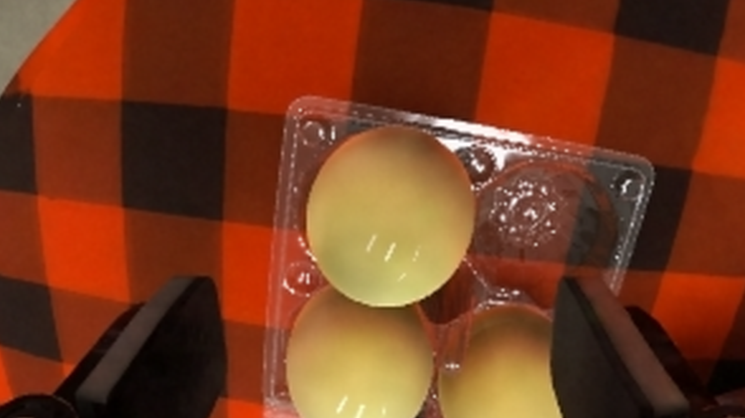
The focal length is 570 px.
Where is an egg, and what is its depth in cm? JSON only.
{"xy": [414, 244], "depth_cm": 12.2}
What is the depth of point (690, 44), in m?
0.174
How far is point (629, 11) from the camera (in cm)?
17.1
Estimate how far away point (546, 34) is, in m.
0.173
